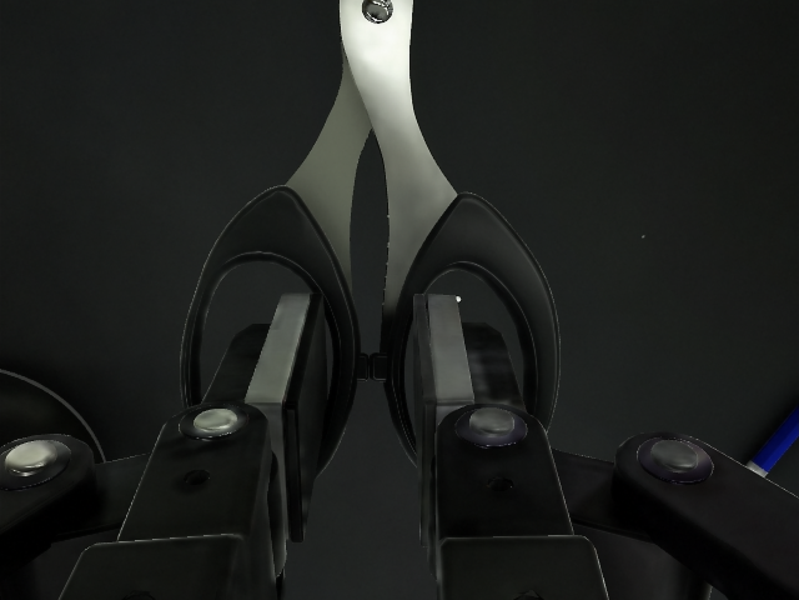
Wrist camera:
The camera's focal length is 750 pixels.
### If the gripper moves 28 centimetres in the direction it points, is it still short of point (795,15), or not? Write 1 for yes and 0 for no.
0

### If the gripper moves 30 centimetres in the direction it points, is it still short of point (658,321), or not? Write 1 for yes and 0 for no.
0

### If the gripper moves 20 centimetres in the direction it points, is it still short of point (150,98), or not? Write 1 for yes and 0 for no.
0

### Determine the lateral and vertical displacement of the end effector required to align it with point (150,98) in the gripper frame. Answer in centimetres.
7.2 centimetres to the left and 2.2 centimetres up

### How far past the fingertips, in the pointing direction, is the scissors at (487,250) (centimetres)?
0.5 centimetres

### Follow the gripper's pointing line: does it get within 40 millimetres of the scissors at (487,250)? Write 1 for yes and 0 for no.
1

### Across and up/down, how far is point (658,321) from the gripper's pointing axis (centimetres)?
9.8 centimetres to the right and 5.7 centimetres down

